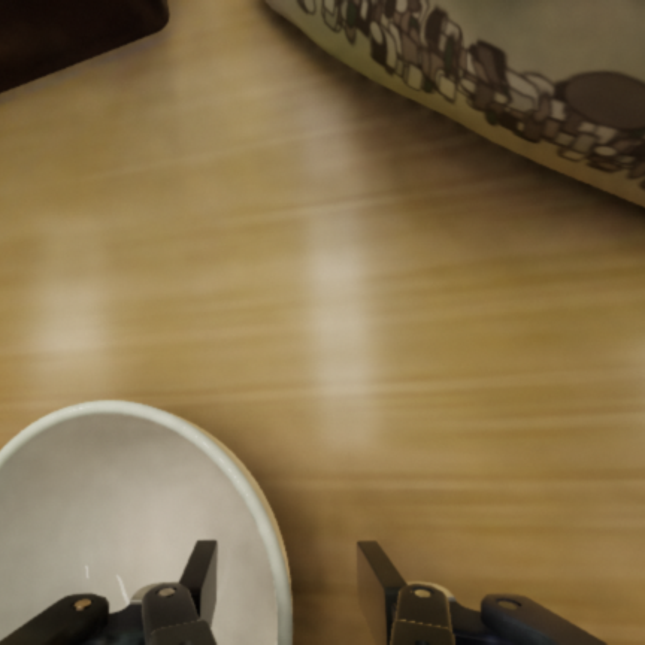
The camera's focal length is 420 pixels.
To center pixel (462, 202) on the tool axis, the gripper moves 8.2cm to the right and 14.7cm up.
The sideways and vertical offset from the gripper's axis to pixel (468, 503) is 7.5cm to the right and 1.7cm up.
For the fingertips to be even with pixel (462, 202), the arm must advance 1.9cm.
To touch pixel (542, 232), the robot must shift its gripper 11.2cm to the right, 13.0cm up and 1.2cm forward.
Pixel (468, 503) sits 17.3cm from the camera.
